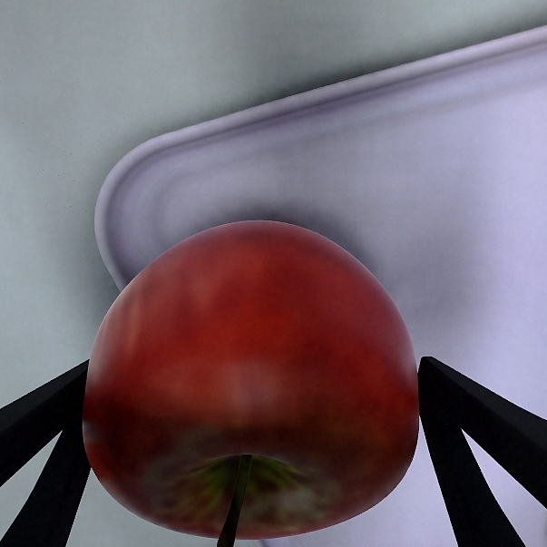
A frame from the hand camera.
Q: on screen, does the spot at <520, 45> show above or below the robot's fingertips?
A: Above
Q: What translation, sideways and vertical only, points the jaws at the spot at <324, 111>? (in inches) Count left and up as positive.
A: [-0.7, 2.7]
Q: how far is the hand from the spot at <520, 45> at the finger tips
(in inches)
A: 4.2
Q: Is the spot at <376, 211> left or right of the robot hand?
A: right
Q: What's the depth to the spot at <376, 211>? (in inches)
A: 5.0
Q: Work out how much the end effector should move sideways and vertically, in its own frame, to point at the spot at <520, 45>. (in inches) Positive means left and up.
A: [-2.5, 3.3]
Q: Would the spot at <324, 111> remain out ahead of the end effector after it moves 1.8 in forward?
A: No
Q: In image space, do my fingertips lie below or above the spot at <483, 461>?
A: Above
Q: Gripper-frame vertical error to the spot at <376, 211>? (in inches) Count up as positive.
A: 1.5
